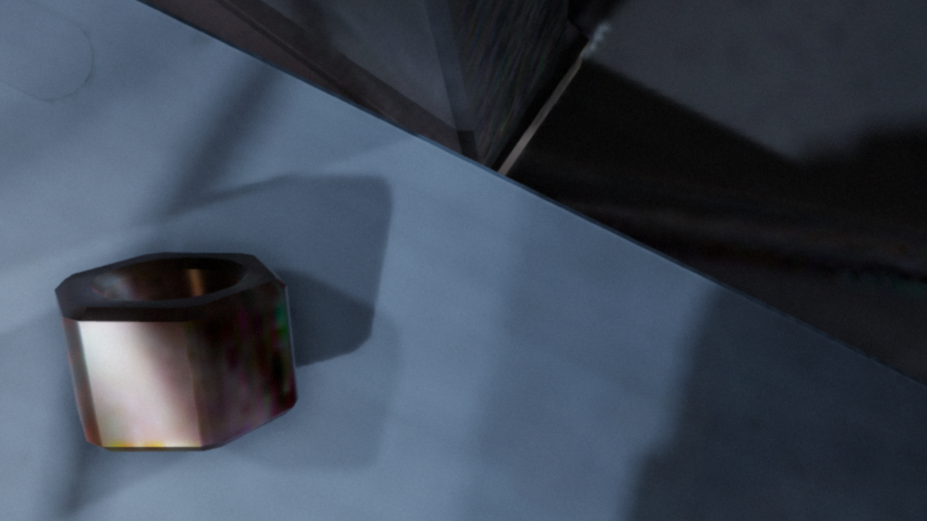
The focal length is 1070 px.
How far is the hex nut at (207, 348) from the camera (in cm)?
9.6
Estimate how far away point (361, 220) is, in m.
0.124
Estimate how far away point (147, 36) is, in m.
0.123
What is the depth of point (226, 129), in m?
0.123
